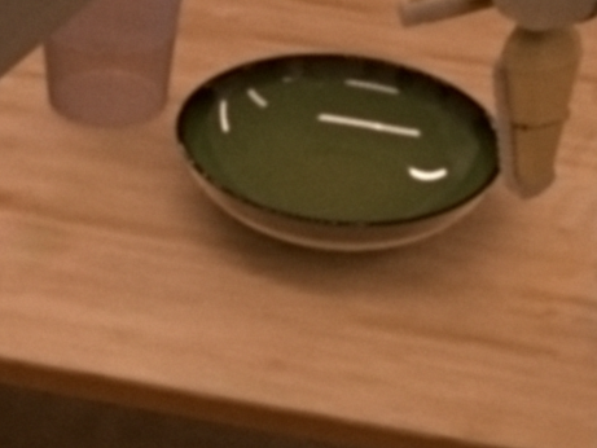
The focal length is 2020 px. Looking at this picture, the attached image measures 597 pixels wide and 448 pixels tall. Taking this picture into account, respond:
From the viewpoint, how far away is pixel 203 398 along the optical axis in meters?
1.072

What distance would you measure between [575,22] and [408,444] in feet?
0.786

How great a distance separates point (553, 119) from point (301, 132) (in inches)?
10.83

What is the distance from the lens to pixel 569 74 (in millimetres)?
1029

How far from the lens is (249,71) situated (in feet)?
4.197

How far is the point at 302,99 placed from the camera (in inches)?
50.91

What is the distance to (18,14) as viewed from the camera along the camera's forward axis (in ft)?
1.574

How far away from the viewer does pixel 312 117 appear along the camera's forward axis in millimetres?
1290

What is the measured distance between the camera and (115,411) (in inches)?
68.55

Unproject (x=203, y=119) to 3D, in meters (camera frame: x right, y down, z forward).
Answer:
(-0.058, -0.064, 1.247)

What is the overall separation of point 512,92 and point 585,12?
67 mm

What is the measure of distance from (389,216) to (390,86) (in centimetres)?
11.7

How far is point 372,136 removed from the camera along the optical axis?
1.283 metres

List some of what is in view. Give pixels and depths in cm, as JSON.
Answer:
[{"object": "green dish", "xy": [306, 153], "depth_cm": 126.7}]

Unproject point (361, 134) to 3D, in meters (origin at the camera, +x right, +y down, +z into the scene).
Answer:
(0.040, -0.057, 1.285)
